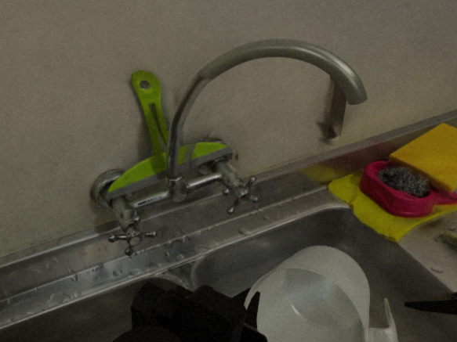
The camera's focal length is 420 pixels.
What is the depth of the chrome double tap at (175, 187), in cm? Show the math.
Real size ≈ 17.8 cm
Edges: (115, 212), (231, 166)
Apparent size = √((231 − 115)² + (212 − 166)²) = 125 px
Distance = focal length × real size ÷ apparent size = 420 × 17.8 ÷ 125 = 59.8 cm
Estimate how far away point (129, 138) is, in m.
0.583
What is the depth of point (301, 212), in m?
0.715
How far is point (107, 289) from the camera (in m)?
0.619
